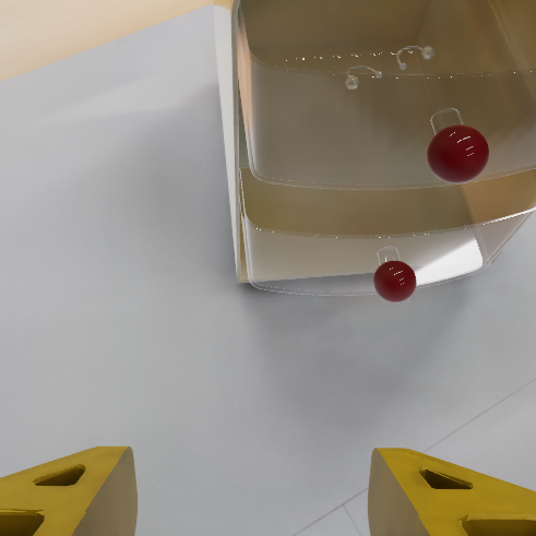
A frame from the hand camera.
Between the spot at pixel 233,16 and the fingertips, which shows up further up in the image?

The spot at pixel 233,16.

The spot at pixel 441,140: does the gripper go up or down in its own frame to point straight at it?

Up.

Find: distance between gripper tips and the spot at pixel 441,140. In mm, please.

114 mm.

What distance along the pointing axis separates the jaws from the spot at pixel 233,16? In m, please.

0.089 m.

